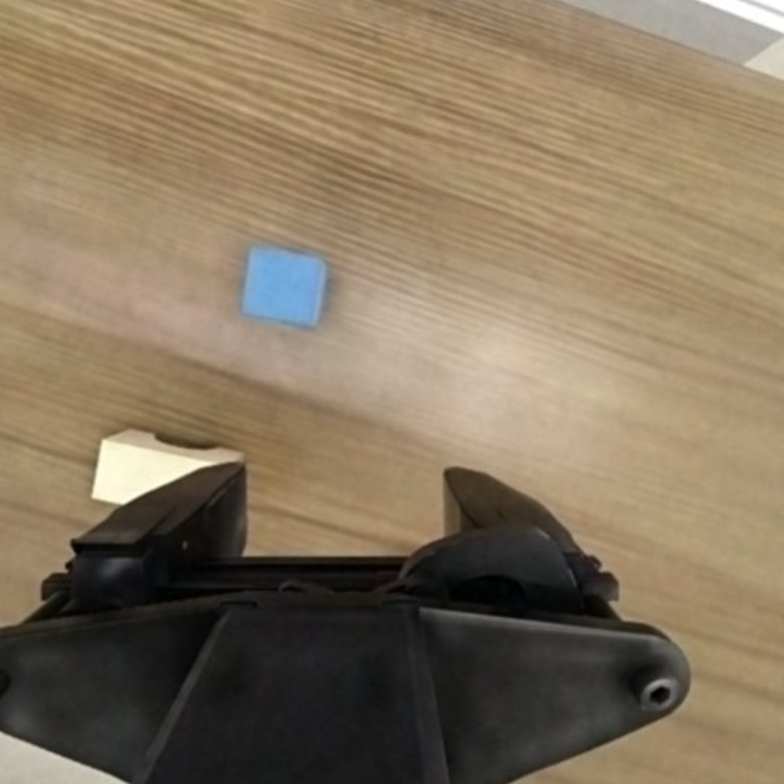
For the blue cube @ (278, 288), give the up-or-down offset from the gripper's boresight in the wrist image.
Up: 6 centimetres
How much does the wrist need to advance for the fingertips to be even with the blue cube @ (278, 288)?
7 centimetres
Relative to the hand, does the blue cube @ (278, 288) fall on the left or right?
Left
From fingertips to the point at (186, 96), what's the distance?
22 centimetres
